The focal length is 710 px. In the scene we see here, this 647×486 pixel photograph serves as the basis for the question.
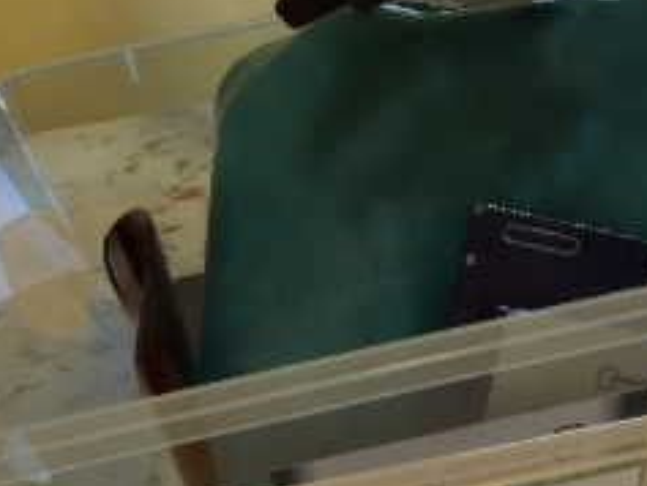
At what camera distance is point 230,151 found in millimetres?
372

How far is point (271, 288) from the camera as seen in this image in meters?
0.32

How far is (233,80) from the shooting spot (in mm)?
422

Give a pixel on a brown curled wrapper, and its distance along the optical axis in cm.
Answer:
[154, 298], 30.4 cm

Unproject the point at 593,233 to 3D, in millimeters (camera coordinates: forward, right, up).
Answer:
(317, 123, 5)

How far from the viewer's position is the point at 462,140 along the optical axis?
32.3cm

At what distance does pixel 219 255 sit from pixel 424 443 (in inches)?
5.04

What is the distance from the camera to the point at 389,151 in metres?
0.33

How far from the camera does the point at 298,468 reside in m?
0.28

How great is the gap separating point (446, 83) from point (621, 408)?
0.523 ft

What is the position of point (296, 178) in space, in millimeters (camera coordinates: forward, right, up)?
(345, -11, 32)

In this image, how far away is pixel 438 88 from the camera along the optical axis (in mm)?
330

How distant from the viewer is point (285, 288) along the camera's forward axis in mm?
318
